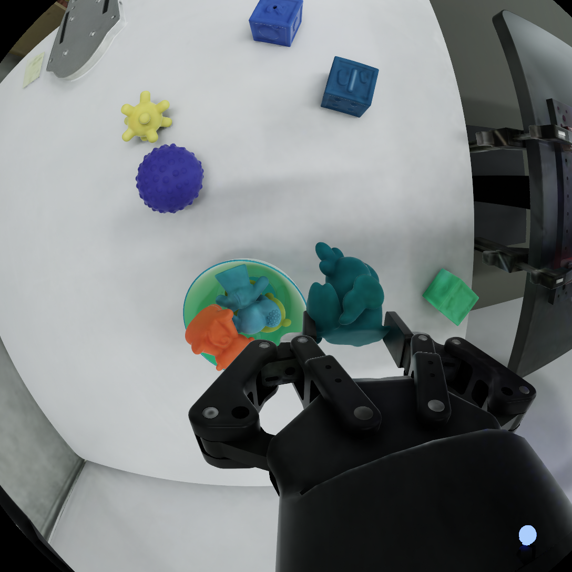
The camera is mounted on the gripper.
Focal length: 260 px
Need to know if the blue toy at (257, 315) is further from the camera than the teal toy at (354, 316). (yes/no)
Yes
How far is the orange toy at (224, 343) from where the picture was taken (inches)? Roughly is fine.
12 inches
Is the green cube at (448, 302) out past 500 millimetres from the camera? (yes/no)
No
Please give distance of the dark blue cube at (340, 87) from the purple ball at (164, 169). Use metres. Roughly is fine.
0.21 metres
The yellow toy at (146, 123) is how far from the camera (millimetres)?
242 millimetres
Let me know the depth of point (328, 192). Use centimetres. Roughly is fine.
32 centimetres
